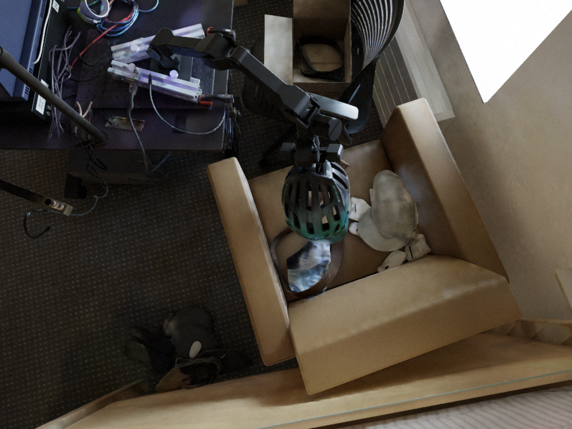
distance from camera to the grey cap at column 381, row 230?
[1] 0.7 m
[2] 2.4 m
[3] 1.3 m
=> 3
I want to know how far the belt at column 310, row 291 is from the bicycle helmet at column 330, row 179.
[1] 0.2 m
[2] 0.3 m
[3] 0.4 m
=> 3
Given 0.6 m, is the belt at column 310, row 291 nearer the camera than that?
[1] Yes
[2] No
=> 2
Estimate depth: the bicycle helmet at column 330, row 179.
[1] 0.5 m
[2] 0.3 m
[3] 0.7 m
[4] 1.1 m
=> 4
